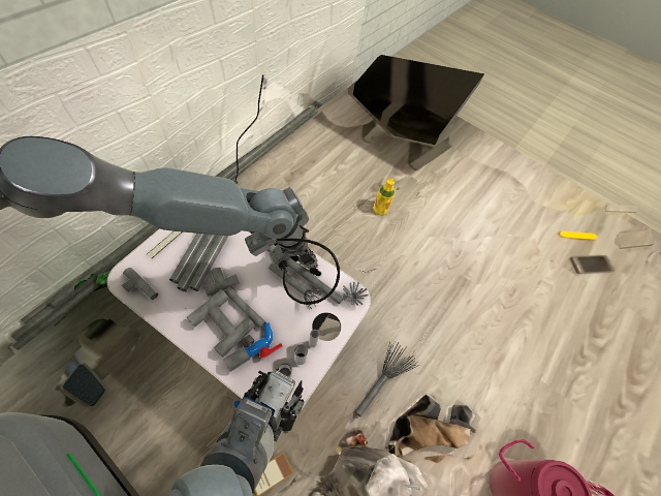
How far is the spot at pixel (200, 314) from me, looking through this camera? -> 84.9 cm.
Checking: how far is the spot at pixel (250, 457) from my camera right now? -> It's roughly 44.0 cm from the lens.
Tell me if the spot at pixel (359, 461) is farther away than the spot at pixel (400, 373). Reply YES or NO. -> NO
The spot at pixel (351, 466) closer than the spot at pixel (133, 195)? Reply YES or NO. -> NO
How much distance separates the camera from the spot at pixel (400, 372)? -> 107.0 cm or so.
